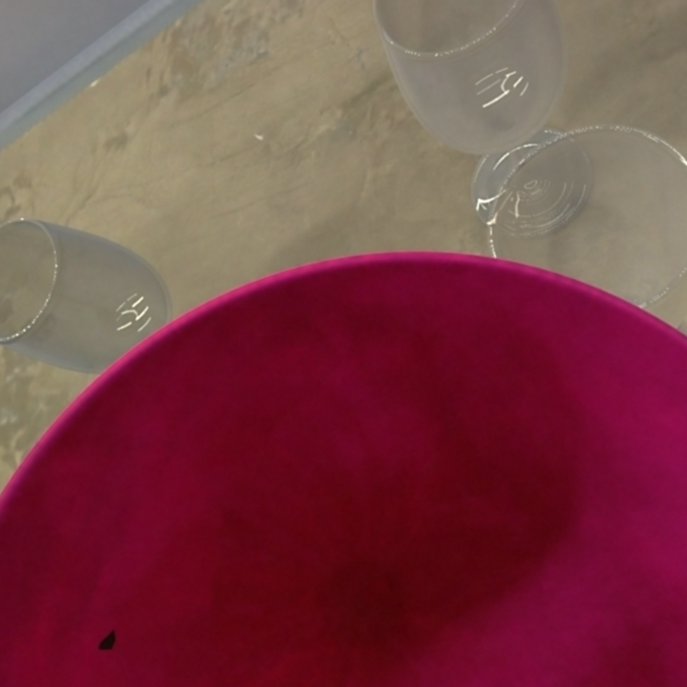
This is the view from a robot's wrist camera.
<question>Between the surface at (379, 308) and the surface at (606, 70), what's the distance in mm?</question>
<answer>387mm</answer>
<question>Where along the depth axis is the surface at (363, 574), counting from the camera in mm?</question>
<answer>158mm</answer>
<question>How far is the surface at (363, 574) located from the surface at (641, 566) in mm?</question>
<answer>75mm</answer>
